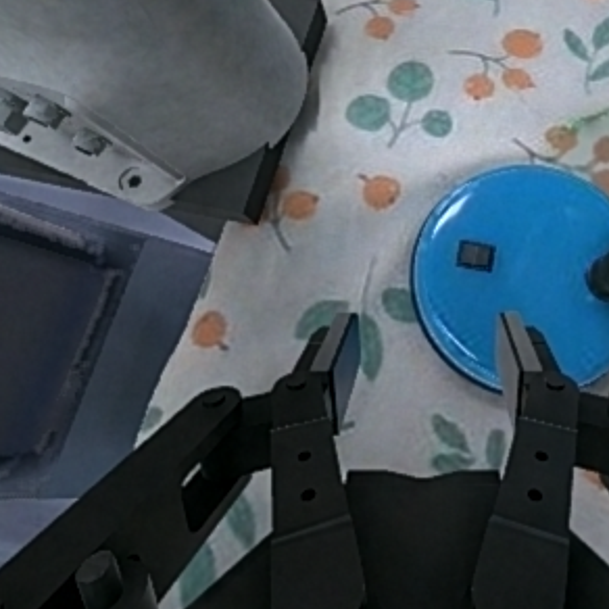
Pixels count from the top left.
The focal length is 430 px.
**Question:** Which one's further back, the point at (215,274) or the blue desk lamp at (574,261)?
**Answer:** point at (215,274)

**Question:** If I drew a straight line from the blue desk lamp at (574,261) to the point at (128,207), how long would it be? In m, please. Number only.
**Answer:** 0.695

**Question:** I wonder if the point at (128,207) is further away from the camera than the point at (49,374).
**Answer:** Yes.

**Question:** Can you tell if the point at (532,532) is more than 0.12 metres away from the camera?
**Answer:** No.

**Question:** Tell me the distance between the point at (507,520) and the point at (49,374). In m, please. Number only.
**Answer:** 0.463

